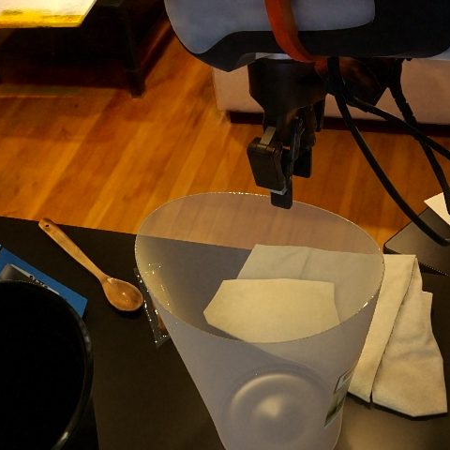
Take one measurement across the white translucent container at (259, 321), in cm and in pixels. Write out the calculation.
Real span ≈ 19.9 cm
Edges: (162, 321), (372, 321)
Span in pixels = 372 − 162 = 210 px
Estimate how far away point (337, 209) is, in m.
2.196
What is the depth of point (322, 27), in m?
0.337
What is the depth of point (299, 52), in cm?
35.8
